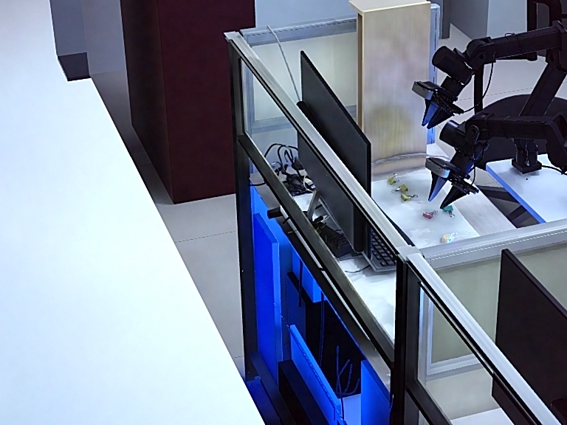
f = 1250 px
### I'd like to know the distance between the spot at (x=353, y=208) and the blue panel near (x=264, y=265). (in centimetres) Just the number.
79

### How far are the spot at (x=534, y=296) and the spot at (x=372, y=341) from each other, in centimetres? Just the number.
52

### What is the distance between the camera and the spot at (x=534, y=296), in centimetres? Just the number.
230

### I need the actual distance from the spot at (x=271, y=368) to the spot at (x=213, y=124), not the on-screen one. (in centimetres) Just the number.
141

